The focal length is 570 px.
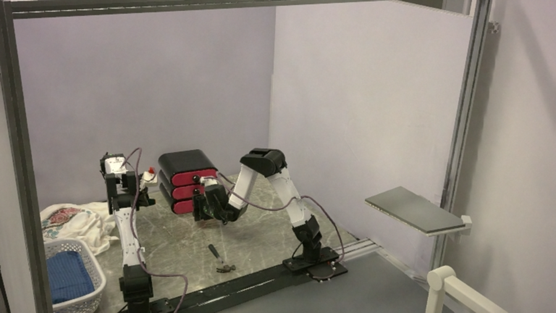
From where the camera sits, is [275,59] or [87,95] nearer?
[87,95]

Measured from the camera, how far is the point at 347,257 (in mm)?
2021

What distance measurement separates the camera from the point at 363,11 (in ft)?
6.47

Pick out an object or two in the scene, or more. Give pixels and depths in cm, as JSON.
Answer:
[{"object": "white basket", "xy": [92, 261], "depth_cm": 178.6}, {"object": "hammer", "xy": [216, 254], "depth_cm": 198.0}]

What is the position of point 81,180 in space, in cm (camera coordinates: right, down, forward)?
(-78.4, 9.7, 227.3)

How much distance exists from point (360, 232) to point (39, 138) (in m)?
1.27

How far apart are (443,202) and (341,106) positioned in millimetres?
586

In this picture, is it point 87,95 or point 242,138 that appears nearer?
point 87,95

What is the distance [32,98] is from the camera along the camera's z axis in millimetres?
2059

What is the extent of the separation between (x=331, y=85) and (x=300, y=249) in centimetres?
63.9

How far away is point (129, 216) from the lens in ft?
5.64

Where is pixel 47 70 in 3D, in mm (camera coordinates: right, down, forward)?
(-829, -308, 2049)

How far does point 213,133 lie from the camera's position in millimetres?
2491

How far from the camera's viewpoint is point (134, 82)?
222.7cm

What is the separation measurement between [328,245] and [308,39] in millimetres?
815

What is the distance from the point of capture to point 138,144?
2.33 meters

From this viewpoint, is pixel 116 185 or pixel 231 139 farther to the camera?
pixel 231 139

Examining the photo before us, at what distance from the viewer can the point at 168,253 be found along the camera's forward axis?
2.00 metres
